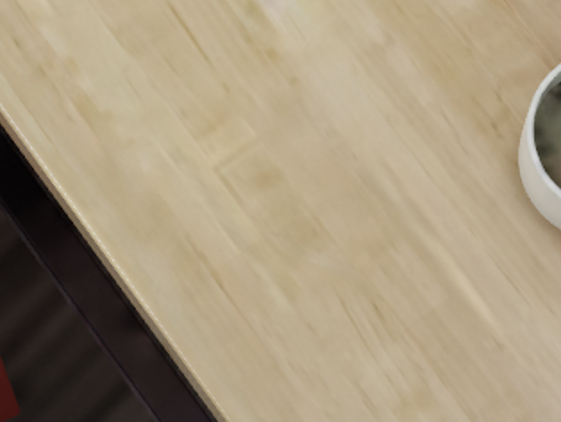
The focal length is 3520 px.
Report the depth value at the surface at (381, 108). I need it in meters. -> Approximately 1.68 metres.
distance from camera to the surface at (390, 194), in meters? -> 1.67 metres, roughly.
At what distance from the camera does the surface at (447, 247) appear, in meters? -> Depth: 1.66 metres.
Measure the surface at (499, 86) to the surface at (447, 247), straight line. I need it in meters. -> About 0.08 metres, straight-line.
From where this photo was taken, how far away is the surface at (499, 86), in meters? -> Maybe 1.68 metres.
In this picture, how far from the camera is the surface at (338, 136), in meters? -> Maybe 1.67 metres.
